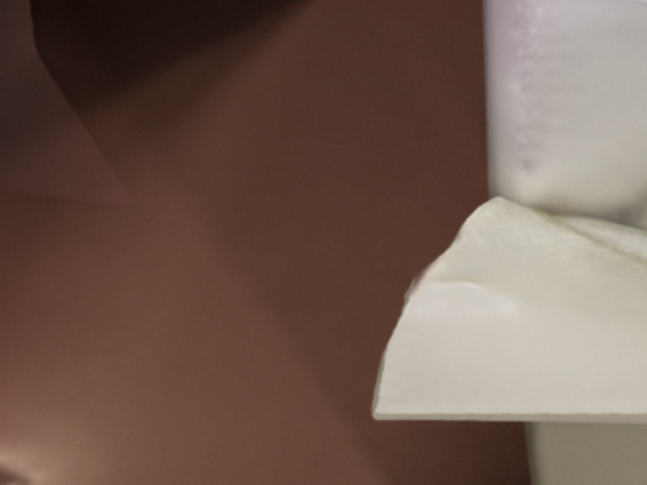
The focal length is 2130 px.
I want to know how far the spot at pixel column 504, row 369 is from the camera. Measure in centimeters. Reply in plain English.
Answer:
Approximately 146cm.
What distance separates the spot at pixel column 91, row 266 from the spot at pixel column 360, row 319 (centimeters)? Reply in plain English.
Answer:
Approximately 32cm.
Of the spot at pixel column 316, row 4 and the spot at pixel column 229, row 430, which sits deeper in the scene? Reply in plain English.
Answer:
The spot at pixel column 316, row 4 is more distant.
